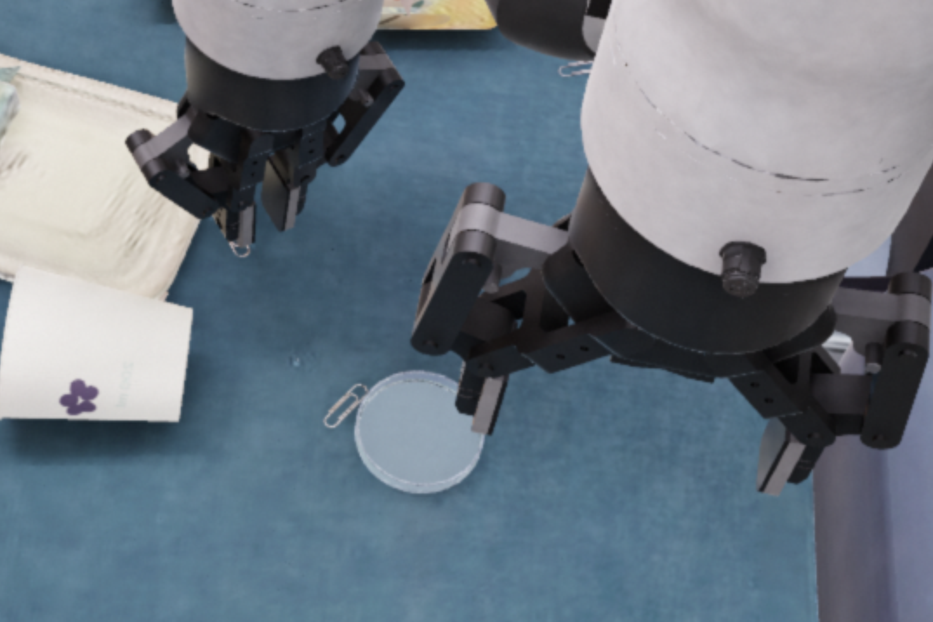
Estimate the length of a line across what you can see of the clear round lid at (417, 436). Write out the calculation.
True size ≈ 6.3 cm
Edge pixels: (386, 377), (445, 489)
Apparent size = √((445 − 386)² + (489 − 377)²) = 127 px
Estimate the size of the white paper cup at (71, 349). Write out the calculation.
True size ≈ 8.1 cm
Edge pixels: (3, 340), (185, 364)
Apparent size = √((185 − 3)² + (364 − 340)²) = 184 px
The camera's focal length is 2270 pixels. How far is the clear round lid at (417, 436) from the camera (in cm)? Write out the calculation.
Distance from the camera = focal length × true size / apparent size = 2270 × 6.3 / 127 = 112.6 cm
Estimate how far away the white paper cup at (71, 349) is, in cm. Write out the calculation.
Distance from the camera = focal length × true size / apparent size = 2270 × 8.1 / 184 = 99.9 cm
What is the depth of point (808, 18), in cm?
48.2
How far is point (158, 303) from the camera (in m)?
1.036
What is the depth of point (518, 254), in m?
0.642
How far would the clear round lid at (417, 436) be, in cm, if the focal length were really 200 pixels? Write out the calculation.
Distance from the camera = focal length × true size / apparent size = 200 × 6.3 / 127 = 9.9 cm
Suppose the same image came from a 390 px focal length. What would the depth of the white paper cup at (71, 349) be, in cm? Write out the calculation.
Distance from the camera = focal length × true size / apparent size = 390 × 8.1 / 184 = 17.2 cm
